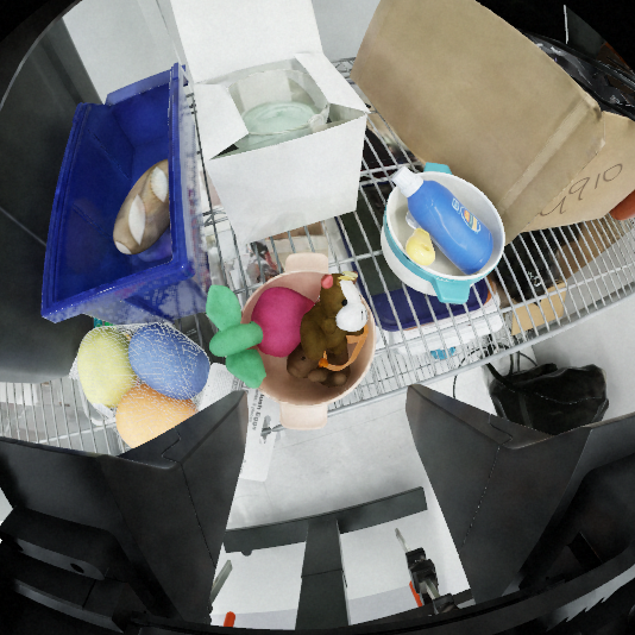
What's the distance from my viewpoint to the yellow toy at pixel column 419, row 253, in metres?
Roughly 0.274 metres from the viewpoint.
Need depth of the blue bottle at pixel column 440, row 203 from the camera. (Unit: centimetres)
The blue bottle at pixel column 440, row 203 sits about 29.1 centimetres away.
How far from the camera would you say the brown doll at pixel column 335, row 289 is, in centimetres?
That's 26.0 centimetres.
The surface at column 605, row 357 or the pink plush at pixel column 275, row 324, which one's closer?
The pink plush at pixel column 275, row 324 is closest.
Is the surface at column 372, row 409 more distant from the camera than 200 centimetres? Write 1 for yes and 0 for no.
0
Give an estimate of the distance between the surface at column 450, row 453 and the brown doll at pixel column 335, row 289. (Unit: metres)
0.191 metres or so.
